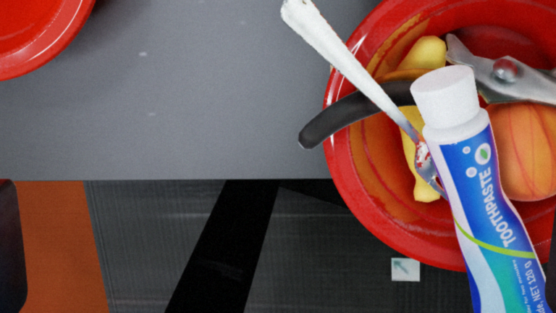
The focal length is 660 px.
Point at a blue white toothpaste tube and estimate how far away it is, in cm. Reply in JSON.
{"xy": [486, 250], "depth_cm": 33.9}
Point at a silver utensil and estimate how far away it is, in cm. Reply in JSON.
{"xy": [308, 27], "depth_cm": 30.1}
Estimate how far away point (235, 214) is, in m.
0.913
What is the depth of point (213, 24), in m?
0.397
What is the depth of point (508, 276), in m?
0.345
